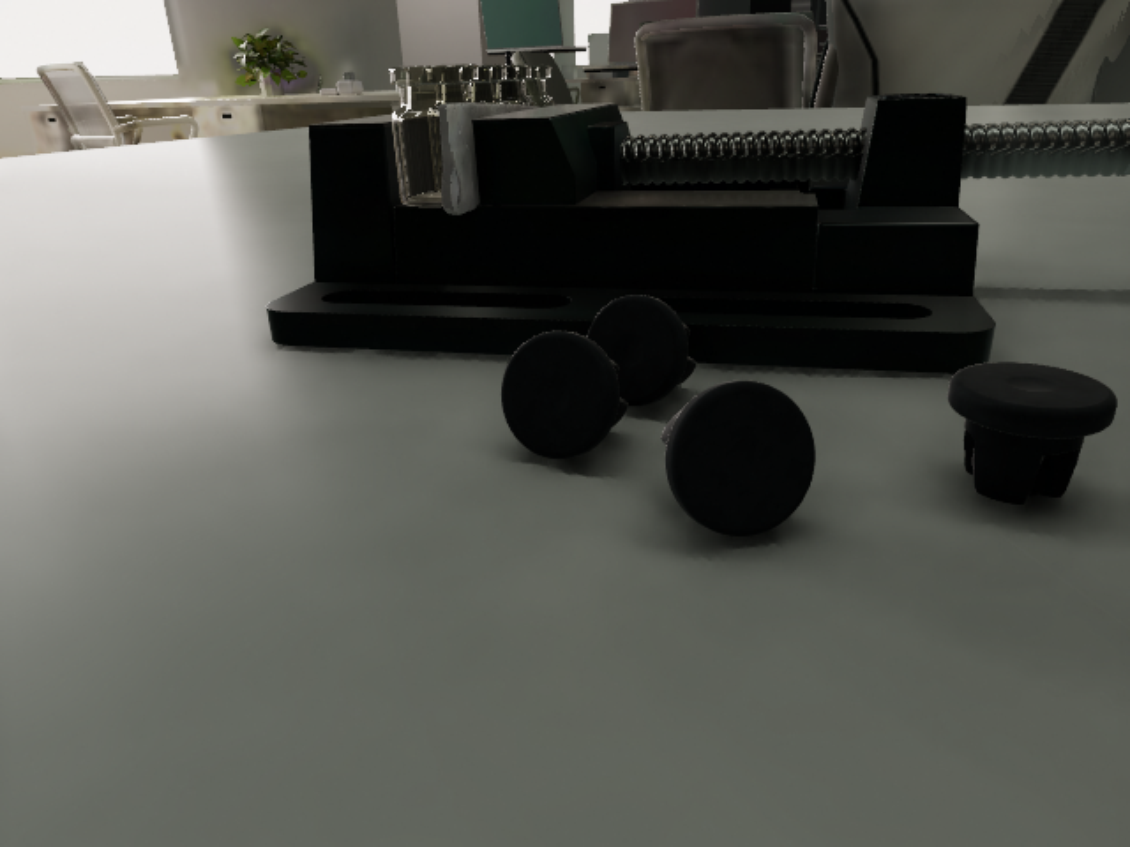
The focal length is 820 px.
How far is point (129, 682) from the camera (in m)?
0.081
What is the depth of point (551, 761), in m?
0.070
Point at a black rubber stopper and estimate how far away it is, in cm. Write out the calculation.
Position in the image: (740, 489)
Opposite edges: (721, 383), (759, 533)
Apparent size = √((759 − 721)² + (533 − 383)²) = 155 px
Physical size ≈ 1.9 cm
Distance = focal length × physical size / apparent size = 820 × 1.9 / 155 = 10.1 cm
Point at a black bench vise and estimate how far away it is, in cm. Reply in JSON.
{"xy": [862, 283], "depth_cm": 17.3}
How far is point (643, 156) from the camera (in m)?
0.209
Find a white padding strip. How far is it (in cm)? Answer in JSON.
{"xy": [451, 131], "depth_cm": 17.0}
